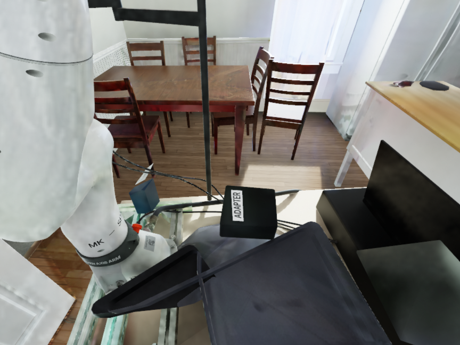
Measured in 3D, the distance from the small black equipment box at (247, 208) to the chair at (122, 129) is 1.86 metres.
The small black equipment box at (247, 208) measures 0.13 metres across.
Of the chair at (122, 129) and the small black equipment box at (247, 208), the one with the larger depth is the chair.
